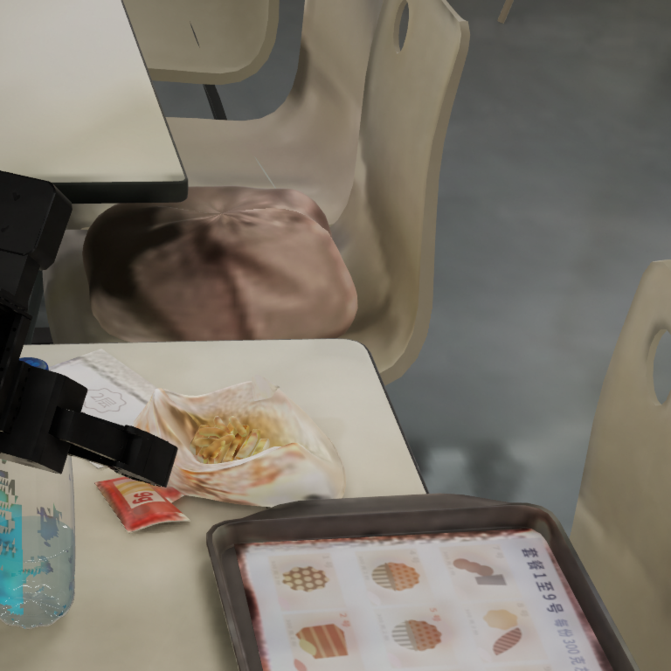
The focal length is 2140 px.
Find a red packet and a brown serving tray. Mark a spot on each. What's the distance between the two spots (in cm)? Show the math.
Red packet: at (132, 505), depth ≈ 176.3 cm
Brown serving tray: at (502, 515), depth ≈ 176.9 cm
Gap in the image plane ≈ 30.6 cm
Depth gap = 176.9 − 176.3 = 0.6 cm
Distance = √(gap in the image plane² + depth gap²) = √(30.6² + 0.6²) = 30.6 cm
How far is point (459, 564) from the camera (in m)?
1.714
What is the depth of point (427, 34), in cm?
272.8
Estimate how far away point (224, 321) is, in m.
2.654
